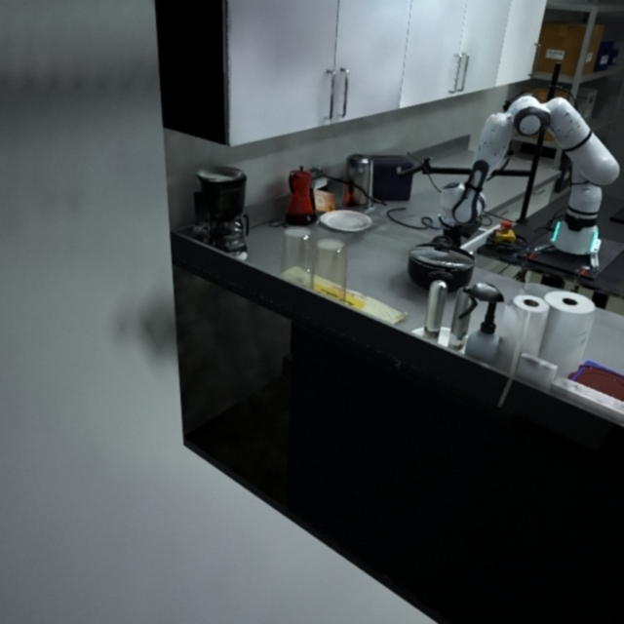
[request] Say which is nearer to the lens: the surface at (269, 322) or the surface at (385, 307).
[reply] the surface at (385, 307)
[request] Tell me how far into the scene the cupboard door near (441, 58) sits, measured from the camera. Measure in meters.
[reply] approx. 2.82m
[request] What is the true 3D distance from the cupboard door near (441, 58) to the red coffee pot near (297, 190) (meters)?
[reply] approx. 0.91m
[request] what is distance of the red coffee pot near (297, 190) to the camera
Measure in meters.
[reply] approx. 2.69m
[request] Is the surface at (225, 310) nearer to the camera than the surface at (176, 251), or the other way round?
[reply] the surface at (176, 251)
